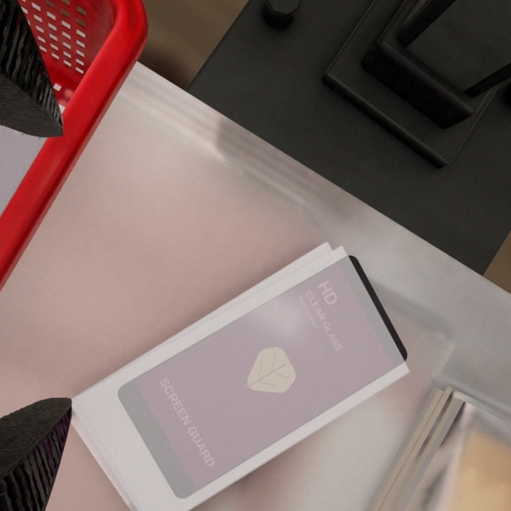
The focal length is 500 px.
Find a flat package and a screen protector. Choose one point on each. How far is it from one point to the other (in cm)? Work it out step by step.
Flat package: pixel (262, 352), depth ≈ 28.9 cm
Screen protector: pixel (360, 273), depth ≈ 29.9 cm
Gap across the image ≈ 7.5 cm
Depth gap = 29.9 - 28.9 = 1.0 cm
Straight-line distance = √(gap across the image² + depth gap²) = √(7.5² + 1.0²) = 7.6 cm
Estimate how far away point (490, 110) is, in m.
0.84
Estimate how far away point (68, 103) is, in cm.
21.3
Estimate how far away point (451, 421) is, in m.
0.30
